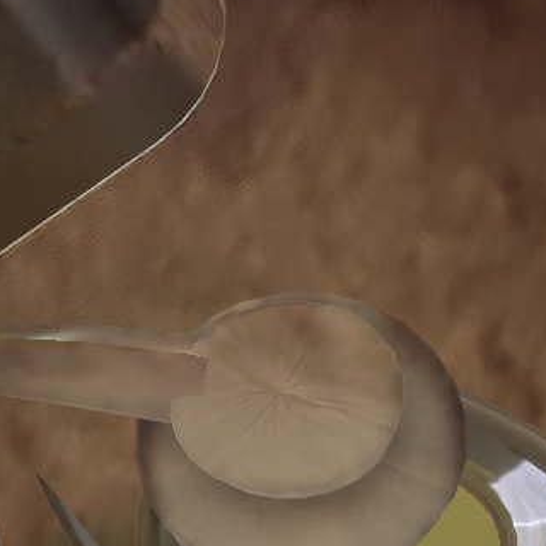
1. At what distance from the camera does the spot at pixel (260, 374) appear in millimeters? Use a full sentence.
In camera coordinates, the spot at pixel (260, 374) has a depth of 98mm.
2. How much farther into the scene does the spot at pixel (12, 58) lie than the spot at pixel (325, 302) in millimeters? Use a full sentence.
The offset in depth of the spot at pixel (12, 58) relative to the spot at pixel (325, 302) is 284mm.
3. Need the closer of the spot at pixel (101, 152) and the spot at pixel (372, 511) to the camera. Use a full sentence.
When the spot at pixel (101, 152) and the spot at pixel (372, 511) are compared by distance to the camera, the closer is the spot at pixel (372, 511).
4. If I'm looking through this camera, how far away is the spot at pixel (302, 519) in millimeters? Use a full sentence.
The camera is separated from the spot at pixel (302, 519) by 116mm.
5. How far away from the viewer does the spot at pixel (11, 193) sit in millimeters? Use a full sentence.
Seen from the camera, the spot at pixel (11, 193) lies at a depth of 393mm.
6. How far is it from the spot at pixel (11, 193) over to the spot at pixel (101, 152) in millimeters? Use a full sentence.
Going straight from the spot at pixel (11, 193) to the spot at pixel (101, 152) covers 31mm.
